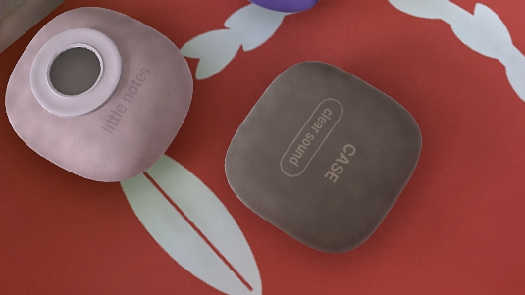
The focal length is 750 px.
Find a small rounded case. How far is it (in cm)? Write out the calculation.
Position in the image: (305, 184)
Opposite edges: (252, 108), (394, 202)
Size in pixels = √((394 - 252)² + (202 - 108)²) = 170 px
True size ≈ 4.9 cm
Distance = focal length · true size / size in pixels = 750 · 4.9 / 170 = 21.6 cm
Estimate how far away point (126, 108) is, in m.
0.214
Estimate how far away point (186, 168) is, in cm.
23.8
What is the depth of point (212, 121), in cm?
24.2
